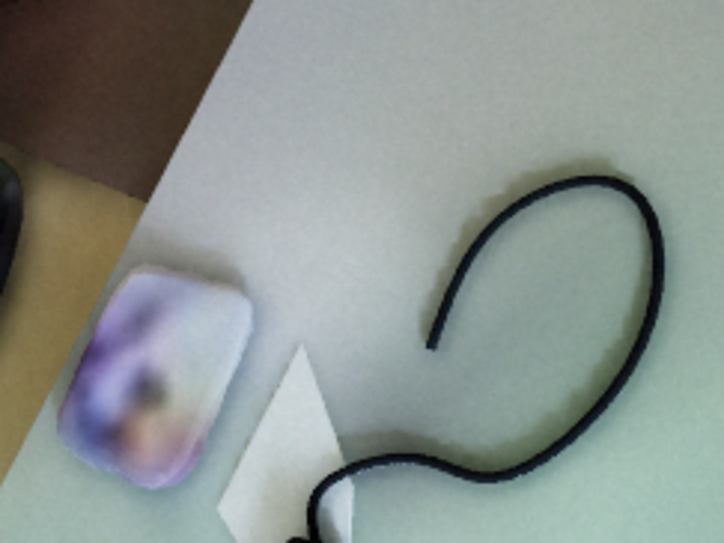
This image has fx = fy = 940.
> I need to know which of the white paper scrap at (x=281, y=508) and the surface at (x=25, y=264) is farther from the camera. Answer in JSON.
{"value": "surface at (x=25, y=264)"}
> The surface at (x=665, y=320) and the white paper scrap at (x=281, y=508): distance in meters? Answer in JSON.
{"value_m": 0.219}
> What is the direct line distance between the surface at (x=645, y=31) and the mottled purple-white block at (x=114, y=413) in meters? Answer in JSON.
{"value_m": 0.372}
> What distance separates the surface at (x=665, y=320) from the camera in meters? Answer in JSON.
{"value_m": 0.471}
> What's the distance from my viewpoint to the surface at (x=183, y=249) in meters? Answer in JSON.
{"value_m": 0.609}
